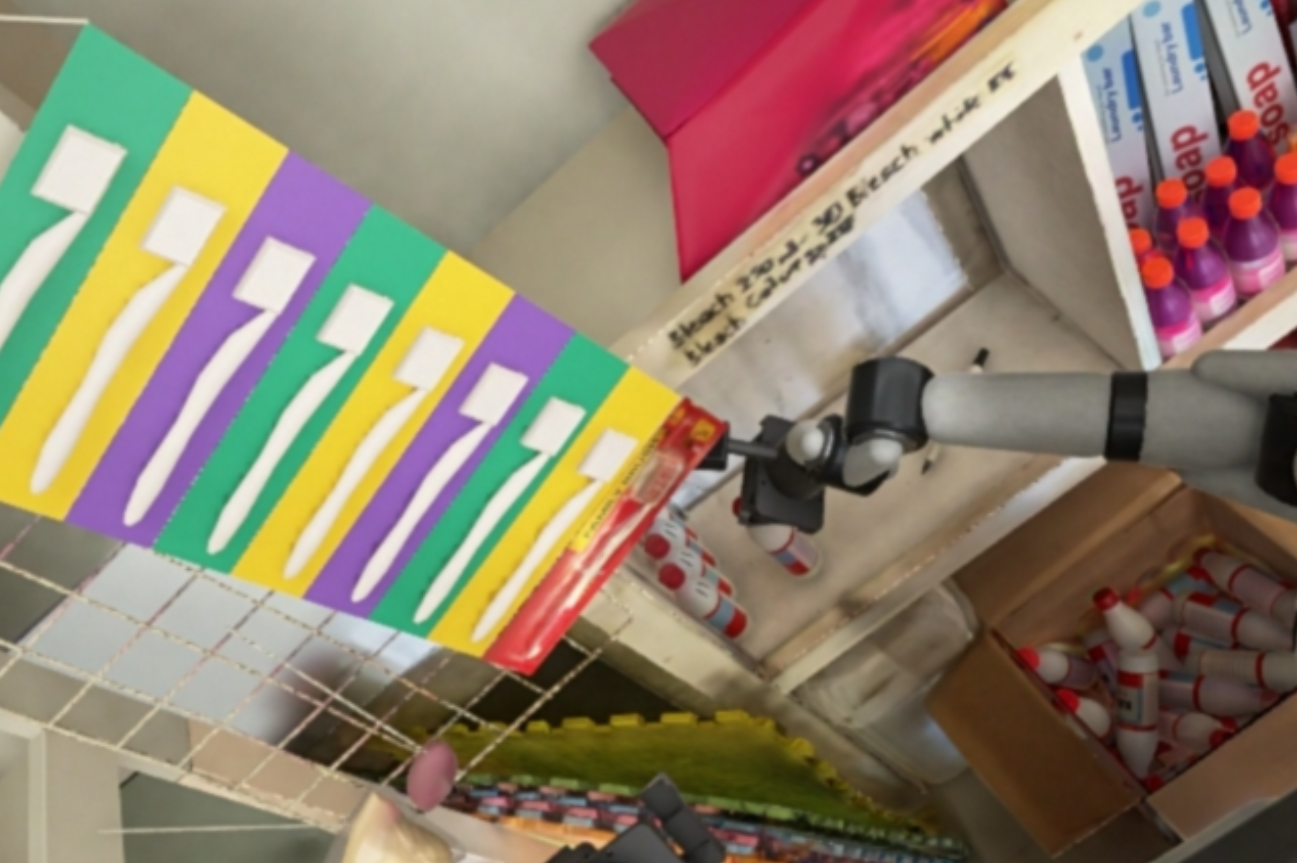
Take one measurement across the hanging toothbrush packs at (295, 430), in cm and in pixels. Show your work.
True size ≈ 23.2 cm
Edge pixels: (220, 572), (406, 223)
Size in pixels = √((406 − 220)² + (572 − 223)²) = 395 px
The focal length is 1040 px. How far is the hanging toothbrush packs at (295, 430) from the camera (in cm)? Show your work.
Depth = focal length × true size ÷ size in pixels = 1040 × 23.2 ÷ 395 = 61.1 cm
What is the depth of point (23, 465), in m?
0.529
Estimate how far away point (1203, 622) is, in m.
1.147
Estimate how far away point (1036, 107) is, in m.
0.768
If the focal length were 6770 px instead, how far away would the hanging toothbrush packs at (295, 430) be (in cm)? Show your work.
Depth = focal length × true size ÷ size in pixels = 6770 × 23.2 ÷ 395 = 397.6 cm
